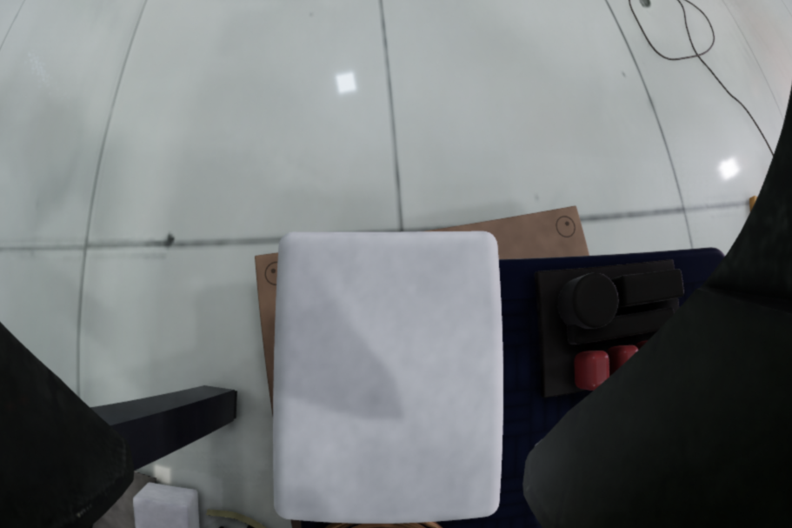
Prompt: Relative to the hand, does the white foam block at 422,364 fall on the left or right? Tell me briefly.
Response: In this image, the white foam block at 422,364 sits on the gripper's right.

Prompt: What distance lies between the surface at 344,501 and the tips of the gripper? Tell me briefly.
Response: Right now, the surface at 344,501 is 40 mm from the gripper tips.

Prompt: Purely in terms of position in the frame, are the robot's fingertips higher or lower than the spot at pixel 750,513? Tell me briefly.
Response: In the frame, the robot's fingertips appear higher than the spot at pixel 750,513.

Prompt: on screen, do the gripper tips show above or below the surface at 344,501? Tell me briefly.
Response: In the 2D image, the gripper tips are above the surface at 344,501.

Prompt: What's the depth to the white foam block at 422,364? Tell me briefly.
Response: The distance from the camera to the white foam block at 422,364 is 106 mm.

